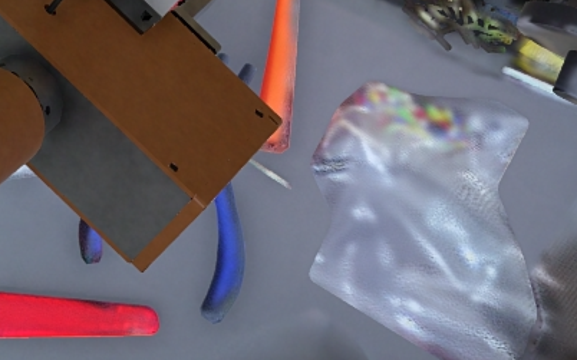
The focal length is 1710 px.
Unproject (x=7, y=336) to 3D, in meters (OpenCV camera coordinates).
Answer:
(-0.136, 0.076, 0.825)

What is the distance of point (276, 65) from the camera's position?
830mm

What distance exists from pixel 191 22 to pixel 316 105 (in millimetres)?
145

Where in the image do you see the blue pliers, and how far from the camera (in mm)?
(228,278), 824 mm

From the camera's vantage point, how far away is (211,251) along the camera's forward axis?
0.840 meters

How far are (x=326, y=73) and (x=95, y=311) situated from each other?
163 mm

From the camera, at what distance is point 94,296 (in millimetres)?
838

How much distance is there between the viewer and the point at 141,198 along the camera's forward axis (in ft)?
2.102

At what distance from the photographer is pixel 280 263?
0.841m

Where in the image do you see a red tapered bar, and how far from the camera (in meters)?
(40, 319), 0.825 meters

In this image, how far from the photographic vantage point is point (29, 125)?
0.606 metres

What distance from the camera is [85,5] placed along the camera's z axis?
666 mm

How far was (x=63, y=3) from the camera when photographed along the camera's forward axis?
657 mm

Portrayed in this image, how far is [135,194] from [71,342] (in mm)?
215

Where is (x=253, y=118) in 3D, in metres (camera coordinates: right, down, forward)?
(-0.014, -0.025, 0.692)
